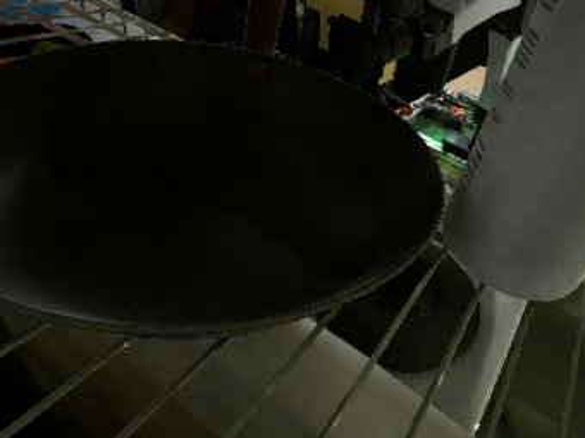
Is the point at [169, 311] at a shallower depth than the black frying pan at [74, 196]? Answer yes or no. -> yes
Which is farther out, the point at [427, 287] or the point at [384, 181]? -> the point at [427, 287]
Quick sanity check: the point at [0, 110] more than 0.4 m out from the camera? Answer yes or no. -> no
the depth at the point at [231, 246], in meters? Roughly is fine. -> 0.20 m
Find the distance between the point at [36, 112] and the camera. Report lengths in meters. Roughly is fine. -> 0.23 m
